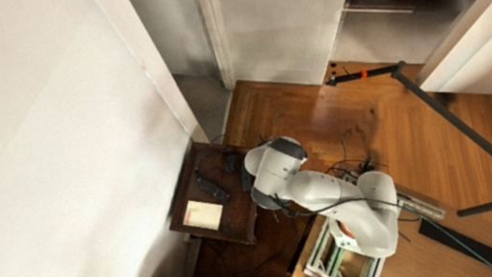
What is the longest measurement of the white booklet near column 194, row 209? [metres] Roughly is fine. 0.2
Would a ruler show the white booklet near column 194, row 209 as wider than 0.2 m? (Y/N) N
